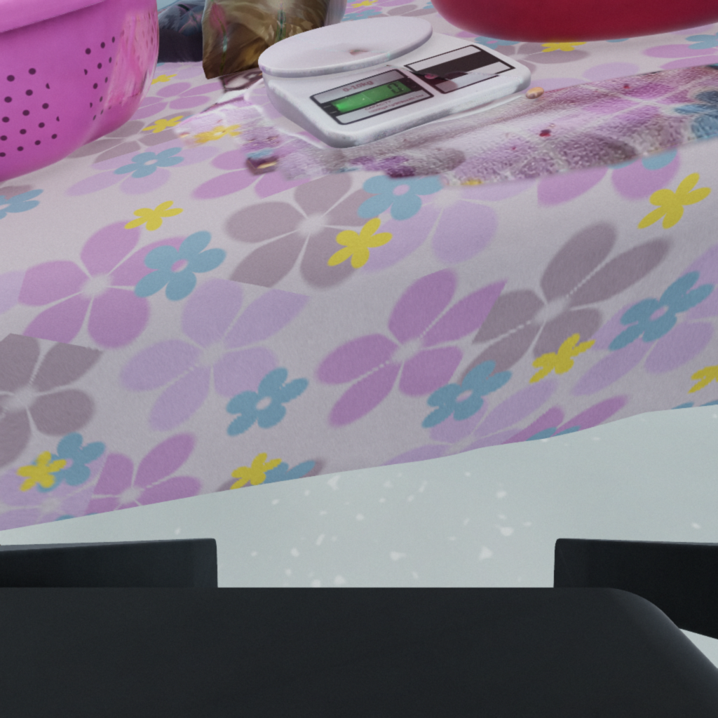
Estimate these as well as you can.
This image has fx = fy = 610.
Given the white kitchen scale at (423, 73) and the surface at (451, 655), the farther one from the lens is the white kitchen scale at (423, 73).
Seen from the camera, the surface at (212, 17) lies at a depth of 23 inches.
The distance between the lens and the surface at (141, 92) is 19 inches.
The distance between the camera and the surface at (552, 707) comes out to 1 inch.
